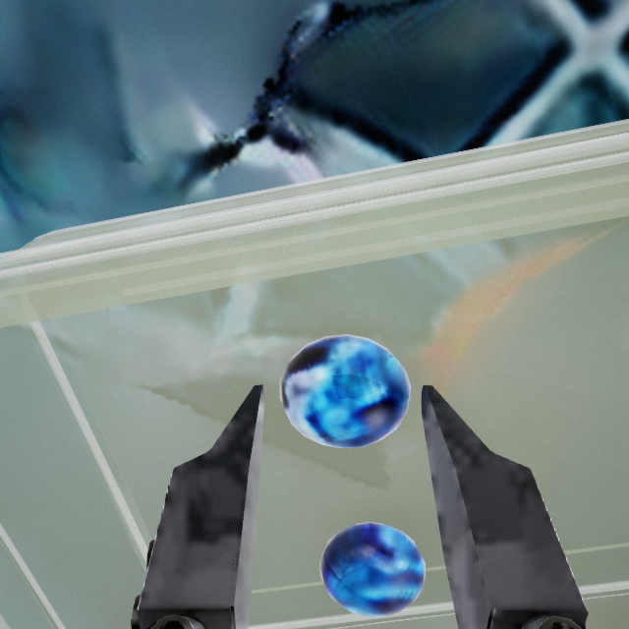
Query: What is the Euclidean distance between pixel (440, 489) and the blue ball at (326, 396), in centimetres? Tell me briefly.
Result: Approximately 3.0 cm.
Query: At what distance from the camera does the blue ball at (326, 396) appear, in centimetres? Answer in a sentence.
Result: It's about 13.3 cm away.
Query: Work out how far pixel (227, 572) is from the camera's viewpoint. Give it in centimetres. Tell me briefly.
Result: 8.8 cm or so.
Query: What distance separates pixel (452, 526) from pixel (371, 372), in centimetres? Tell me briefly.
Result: Approximately 3.7 cm.
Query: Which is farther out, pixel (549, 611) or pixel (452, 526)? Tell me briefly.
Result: Pixel (452, 526), I'd say.
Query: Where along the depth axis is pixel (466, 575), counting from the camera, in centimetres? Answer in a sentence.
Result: Its depth is about 9.7 cm.
